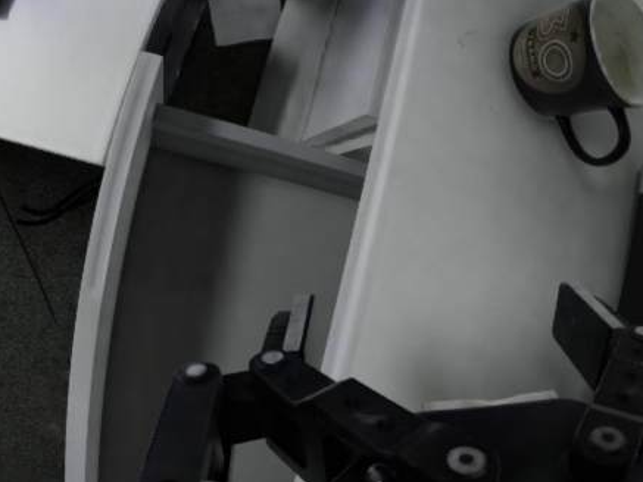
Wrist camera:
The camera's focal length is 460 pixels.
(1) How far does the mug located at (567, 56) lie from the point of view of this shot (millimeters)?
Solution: 263 mm
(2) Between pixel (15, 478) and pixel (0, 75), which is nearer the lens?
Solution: Pixel (0, 75)
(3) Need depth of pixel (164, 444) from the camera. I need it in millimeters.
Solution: 81 mm
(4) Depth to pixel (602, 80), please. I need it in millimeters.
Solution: 248 mm
